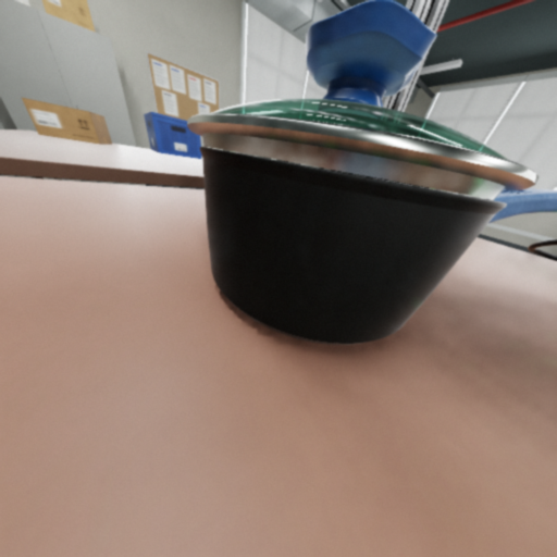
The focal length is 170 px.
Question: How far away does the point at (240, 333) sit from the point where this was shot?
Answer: 9.8cm

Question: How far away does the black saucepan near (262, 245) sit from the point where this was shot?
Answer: 7.1cm

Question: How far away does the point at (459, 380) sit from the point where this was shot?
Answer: 9.5cm

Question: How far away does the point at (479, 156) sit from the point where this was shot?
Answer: 4.2cm

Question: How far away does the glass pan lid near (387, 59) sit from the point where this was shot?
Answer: 7.3cm

